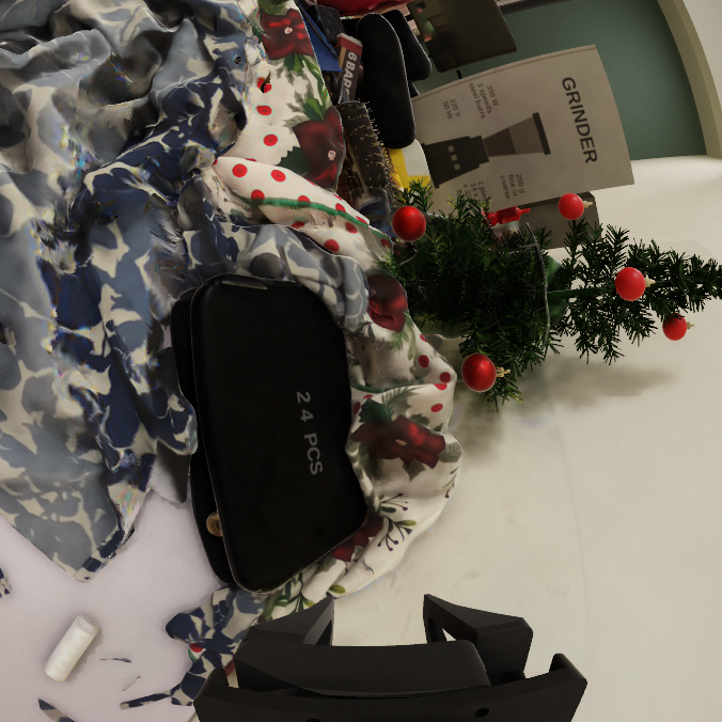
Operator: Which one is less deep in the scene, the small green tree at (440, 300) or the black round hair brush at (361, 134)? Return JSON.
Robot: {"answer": "black round hair brush"}
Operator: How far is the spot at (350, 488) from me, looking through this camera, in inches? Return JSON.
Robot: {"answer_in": 12.1}
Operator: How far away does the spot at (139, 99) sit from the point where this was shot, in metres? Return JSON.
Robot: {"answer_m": 0.163}
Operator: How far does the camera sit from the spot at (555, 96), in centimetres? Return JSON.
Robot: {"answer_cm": 32.6}
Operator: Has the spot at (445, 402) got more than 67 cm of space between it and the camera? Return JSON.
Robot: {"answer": false}
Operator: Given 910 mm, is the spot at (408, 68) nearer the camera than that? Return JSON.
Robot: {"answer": true}
